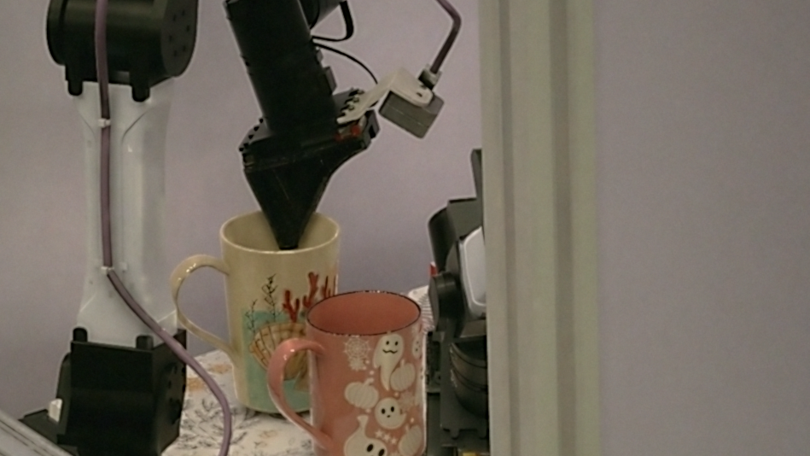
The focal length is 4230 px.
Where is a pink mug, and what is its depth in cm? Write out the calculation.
Pixel: (357, 431)
Opposite edges: (267, 385), (424, 381)
Size in the image = sqrt((424 - 267)**2 + (385 - 381)**2) = 157 px
True size ~ 12.4 cm
Distance = focal length * true size / size in the image = 4230 * 12.4 / 157 = 334.1 cm
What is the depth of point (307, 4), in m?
3.277
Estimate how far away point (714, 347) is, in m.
2.104
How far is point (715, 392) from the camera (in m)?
2.114
